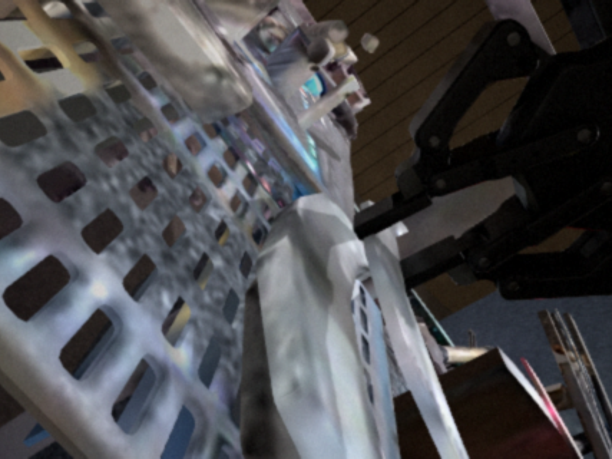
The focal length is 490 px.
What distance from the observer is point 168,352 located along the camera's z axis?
0.491 ft

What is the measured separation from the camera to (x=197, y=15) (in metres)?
0.256

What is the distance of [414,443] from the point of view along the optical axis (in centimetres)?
80.4

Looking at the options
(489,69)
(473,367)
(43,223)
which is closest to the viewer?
(43,223)

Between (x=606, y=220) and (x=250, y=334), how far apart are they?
0.526 ft

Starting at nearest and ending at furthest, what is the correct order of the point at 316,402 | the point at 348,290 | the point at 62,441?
the point at 62,441 < the point at 316,402 < the point at 348,290

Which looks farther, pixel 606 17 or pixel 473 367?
pixel 473 367

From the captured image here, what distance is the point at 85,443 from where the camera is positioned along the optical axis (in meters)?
0.108

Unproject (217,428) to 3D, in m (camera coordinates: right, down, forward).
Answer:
(-0.028, 0.062, 0.152)

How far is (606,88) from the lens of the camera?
0.640 ft

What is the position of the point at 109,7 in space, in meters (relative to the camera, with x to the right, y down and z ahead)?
(-0.091, -0.103, 0.226)

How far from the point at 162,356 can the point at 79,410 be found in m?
0.036

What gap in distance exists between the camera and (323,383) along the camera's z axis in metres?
0.178

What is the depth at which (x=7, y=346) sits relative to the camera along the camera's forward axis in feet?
0.340

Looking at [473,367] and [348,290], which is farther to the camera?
[473,367]

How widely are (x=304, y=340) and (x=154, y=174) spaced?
3.53 inches

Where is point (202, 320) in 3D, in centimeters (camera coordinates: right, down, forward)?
(-3.7, 3.3, 17.5)

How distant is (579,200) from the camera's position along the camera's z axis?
20.6 centimetres

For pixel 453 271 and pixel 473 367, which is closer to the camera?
pixel 453 271

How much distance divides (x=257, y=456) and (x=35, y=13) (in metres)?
0.175

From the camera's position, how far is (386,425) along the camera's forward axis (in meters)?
0.293

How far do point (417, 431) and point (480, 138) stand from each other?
682 mm

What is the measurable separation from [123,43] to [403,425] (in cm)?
71.8
